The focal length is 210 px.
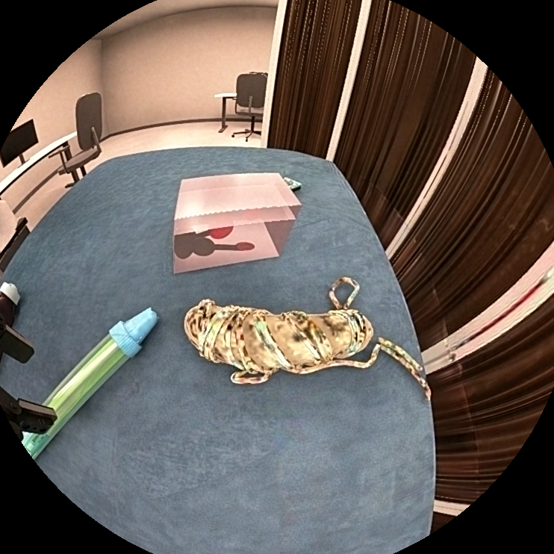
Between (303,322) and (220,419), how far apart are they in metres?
0.104

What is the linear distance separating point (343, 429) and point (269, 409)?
0.222 ft

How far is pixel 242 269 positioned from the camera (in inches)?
9.11

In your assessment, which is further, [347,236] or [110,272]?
[347,236]

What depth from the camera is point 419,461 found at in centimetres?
11.2

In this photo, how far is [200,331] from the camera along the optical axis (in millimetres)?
137

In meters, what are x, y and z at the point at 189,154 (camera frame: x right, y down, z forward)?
(-0.230, -0.325, 0.447)

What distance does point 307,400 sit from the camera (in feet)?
0.503

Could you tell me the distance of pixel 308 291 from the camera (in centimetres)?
22.4

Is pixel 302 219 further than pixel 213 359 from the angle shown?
Yes

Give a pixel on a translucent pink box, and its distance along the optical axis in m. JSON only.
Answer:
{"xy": [269, 235], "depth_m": 0.221}

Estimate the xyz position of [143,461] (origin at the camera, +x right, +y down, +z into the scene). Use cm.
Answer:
(-10.8, 15.1, 9.6)

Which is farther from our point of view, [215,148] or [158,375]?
[215,148]

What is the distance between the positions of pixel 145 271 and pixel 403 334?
1.016 ft

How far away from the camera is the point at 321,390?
160 mm

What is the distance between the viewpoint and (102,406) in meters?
0.113

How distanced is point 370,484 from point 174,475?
0.166m

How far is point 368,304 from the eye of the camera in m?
0.223
